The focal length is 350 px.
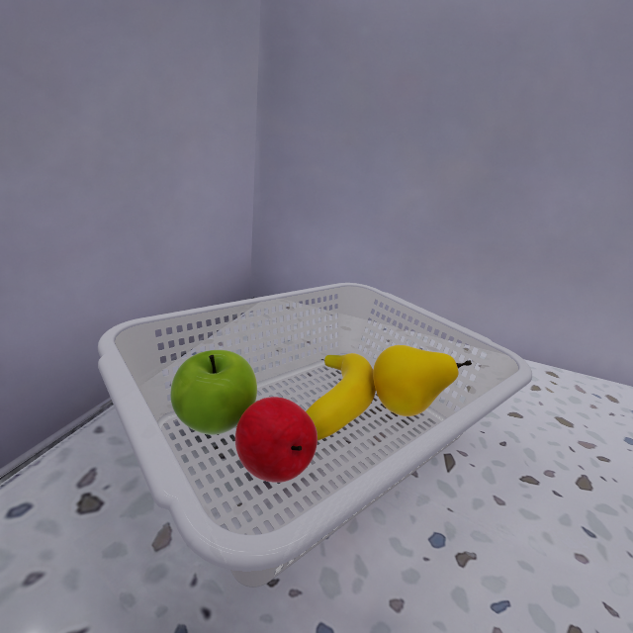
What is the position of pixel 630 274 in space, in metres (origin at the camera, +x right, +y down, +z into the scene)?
(0.447, -0.060, 0.500)

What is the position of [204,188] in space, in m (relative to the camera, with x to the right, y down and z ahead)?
(-0.166, -0.189, 0.519)

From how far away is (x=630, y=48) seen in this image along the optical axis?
0.42 metres

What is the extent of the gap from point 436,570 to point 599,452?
27.2cm

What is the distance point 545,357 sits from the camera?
1.907 ft

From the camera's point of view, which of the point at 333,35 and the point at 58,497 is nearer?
the point at 58,497

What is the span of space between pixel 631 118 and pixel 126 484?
27.44 inches

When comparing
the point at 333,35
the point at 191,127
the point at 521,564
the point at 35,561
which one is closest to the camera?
the point at 35,561

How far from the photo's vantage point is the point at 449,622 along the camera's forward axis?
233mm

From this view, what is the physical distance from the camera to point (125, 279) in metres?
0.42

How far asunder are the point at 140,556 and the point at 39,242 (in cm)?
28.1

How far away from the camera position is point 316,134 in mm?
583

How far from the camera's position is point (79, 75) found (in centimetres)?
32.1

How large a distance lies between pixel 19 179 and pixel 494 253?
1.934 ft

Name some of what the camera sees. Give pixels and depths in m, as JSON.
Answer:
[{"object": "green apple", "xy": [199, 401], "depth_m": 0.306}, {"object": "white plastic basket", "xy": [136, 367], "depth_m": 0.330}, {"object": "yellow banana", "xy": [355, 401], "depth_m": 0.366}, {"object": "red apple", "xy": [275, 427], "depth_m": 0.276}, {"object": "yellow pear", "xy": [407, 393], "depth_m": 0.367}]

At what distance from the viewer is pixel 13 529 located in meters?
0.25

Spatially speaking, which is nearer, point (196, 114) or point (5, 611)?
point (5, 611)

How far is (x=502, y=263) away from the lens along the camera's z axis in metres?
0.55
